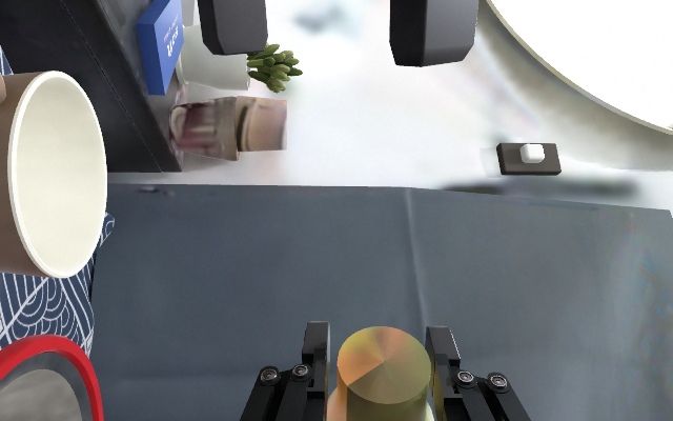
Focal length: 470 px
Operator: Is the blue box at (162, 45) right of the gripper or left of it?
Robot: Hmm, left.
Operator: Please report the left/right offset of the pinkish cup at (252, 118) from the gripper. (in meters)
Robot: Around 0.107 m left.
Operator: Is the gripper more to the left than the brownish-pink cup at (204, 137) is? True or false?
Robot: false
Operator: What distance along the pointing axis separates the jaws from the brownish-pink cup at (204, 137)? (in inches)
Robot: Around 11.6 in forward.
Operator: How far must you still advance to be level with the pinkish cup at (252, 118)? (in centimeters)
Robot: 31.3 cm more.
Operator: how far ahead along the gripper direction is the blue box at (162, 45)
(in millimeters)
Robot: About 243 mm along the axis.
